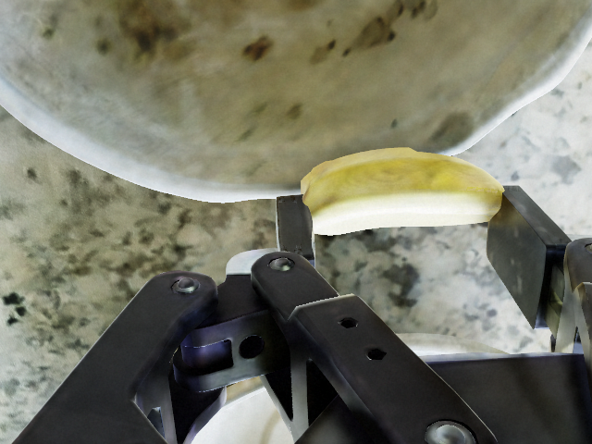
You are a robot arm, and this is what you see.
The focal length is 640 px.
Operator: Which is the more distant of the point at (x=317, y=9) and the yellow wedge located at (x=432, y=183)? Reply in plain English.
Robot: Looks like the point at (x=317, y=9).
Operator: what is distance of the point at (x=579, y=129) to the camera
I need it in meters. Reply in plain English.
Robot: It's roughly 0.246 m from the lens.
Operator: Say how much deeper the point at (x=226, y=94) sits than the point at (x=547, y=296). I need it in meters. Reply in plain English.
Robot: By about 0.064 m.
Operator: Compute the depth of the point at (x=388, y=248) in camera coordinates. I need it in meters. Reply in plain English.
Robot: About 0.264 m from the camera.
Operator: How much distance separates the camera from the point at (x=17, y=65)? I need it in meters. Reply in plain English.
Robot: Roughly 0.173 m.
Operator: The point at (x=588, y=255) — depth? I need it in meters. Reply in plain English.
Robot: 0.125 m, roughly.
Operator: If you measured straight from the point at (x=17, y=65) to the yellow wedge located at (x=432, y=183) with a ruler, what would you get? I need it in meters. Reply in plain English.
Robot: It's about 0.115 m.
